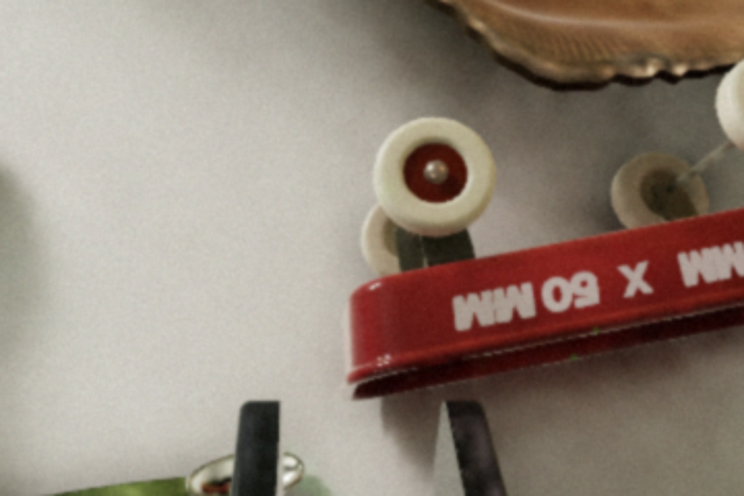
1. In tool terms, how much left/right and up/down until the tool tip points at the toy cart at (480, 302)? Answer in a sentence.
Shift it 19 mm to the right and 25 mm up.
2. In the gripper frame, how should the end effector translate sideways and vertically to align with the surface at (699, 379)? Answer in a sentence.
The alignment correction needed for the surface at (699, 379) in the gripper frame is 76 mm to the right and 14 mm down.
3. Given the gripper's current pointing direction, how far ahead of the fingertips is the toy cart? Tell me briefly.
Looks like 6 mm.
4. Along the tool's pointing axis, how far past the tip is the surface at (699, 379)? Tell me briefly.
32 mm forward.
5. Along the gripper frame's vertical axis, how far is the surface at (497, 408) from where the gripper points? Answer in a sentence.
For the arm to point straight at the surface at (497, 408), its up/down shift in the gripper frame is 19 mm down.
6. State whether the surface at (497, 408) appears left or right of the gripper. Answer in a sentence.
I'd say right.
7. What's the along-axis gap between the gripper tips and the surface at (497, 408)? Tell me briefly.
About 28 mm, forward only.
